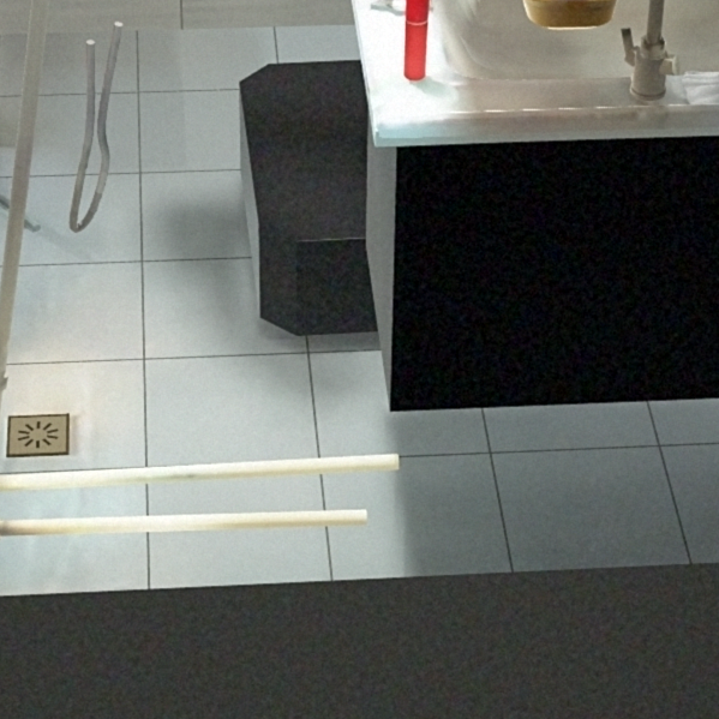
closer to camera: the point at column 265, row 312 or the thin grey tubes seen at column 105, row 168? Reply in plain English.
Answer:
The thin grey tubes seen at column 105, row 168, it seems.
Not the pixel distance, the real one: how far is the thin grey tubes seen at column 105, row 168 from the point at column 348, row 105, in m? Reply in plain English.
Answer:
Somewhere around 1.22 m.
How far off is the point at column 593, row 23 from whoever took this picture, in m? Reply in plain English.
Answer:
The depth is 3.56 m.
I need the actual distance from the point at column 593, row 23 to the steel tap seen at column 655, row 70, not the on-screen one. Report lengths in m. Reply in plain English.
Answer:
I'd say 0.17 m.
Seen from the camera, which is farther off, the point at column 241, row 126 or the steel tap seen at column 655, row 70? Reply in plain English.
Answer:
The more distant is the point at column 241, row 126.
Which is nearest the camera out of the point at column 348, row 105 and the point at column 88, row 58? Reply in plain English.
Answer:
That's the point at column 88, row 58.
